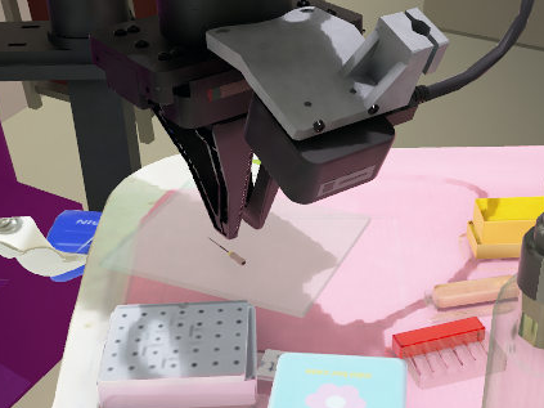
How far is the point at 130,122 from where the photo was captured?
2.445ft

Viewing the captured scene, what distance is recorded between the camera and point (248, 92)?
353 millimetres

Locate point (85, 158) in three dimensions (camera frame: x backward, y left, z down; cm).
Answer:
(-74.0, 15.6, -3.8)

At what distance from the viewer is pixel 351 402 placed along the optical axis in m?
0.306

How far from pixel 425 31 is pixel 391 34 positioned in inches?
0.59

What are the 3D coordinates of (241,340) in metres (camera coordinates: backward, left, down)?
(-0.366, 0.013, 0.057)

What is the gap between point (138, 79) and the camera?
34.3 centimetres

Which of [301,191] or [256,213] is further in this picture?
[256,213]

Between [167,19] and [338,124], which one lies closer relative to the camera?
[338,124]

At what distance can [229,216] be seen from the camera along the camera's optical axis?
40.3 cm

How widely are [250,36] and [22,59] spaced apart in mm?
396

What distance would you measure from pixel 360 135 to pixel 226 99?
6.3 cm

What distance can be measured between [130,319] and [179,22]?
5.02 inches

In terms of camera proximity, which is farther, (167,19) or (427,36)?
(167,19)

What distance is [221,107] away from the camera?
1.144 ft

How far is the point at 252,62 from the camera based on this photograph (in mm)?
315

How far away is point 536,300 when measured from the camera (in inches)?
10.49
